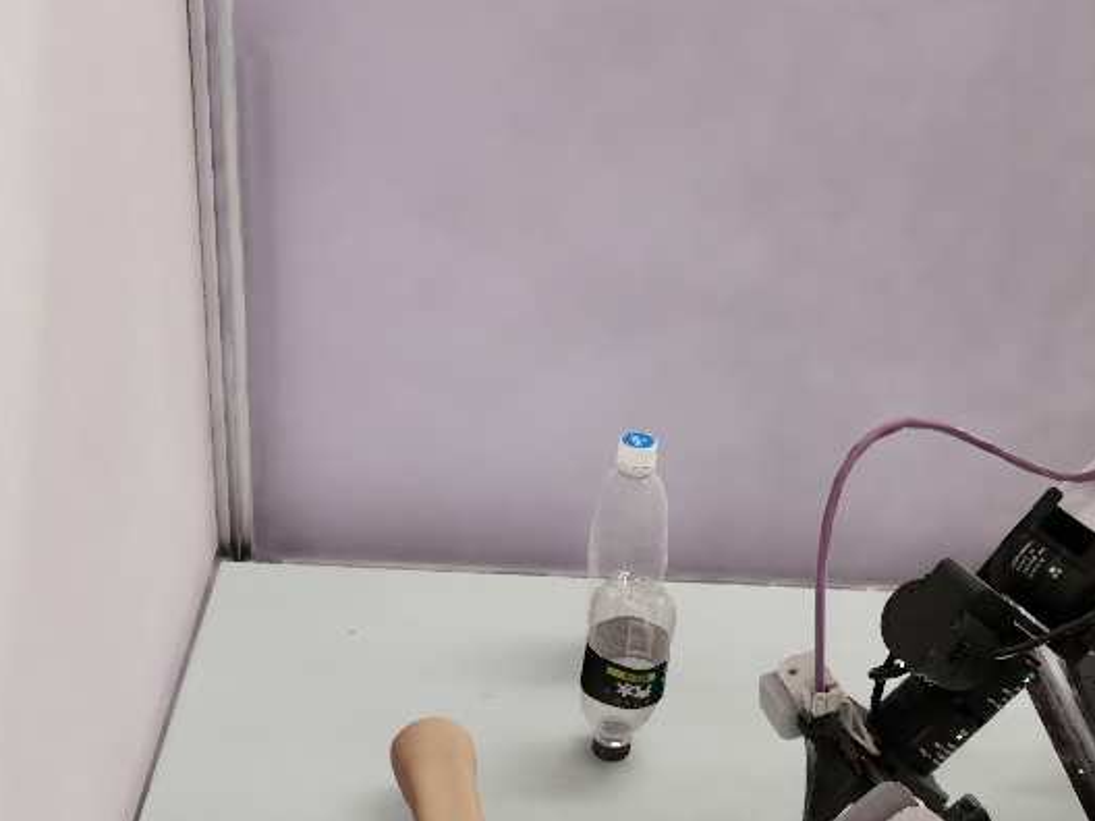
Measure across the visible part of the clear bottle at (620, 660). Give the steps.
Physical size ≈ 6.1 cm
Edges: (585, 654), (667, 669)
Size in pixels = √((667 − 585)² + (669 − 654)²) = 83 px
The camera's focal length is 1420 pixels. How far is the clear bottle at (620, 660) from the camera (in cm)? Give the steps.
Distance = focal length × physical size / size in pixels = 1420 × 6.1 / 83 = 104.4 cm
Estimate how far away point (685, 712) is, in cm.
116.3
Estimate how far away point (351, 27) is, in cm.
109.6
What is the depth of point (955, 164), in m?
1.201
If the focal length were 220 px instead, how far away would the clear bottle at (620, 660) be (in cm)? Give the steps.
Distance = focal length × physical size / size in pixels = 220 × 6.1 / 83 = 16.2 cm
